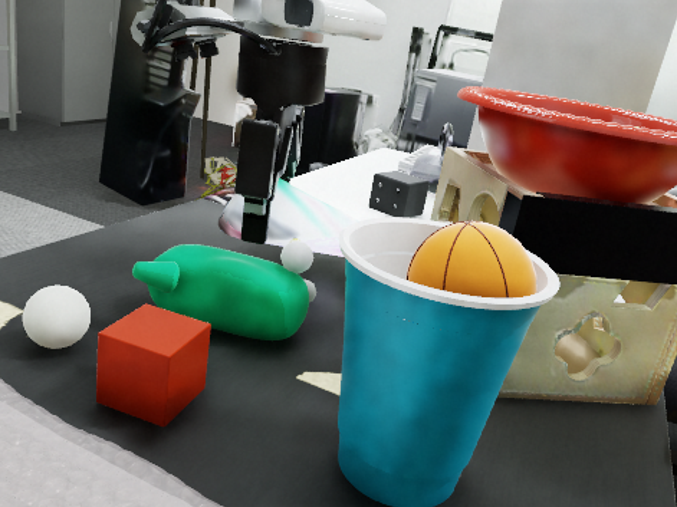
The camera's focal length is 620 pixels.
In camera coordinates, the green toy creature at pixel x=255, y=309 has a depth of 0.413 metres.
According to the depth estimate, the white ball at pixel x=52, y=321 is 0.359 metres from the camera.
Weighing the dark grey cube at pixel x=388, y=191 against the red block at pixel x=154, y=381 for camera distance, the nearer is the red block.
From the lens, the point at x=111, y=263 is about 0.511 metres away.
